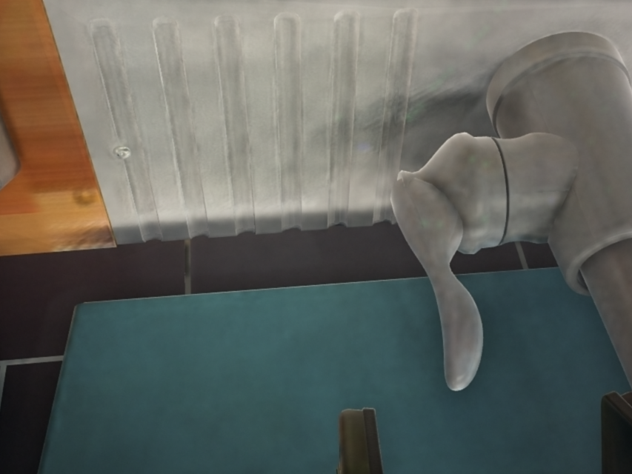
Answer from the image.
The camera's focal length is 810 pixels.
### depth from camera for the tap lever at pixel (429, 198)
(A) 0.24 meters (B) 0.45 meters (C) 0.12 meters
A

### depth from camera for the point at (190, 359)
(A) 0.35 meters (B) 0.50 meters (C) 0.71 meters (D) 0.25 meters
D

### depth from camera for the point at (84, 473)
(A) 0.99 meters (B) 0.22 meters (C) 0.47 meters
B

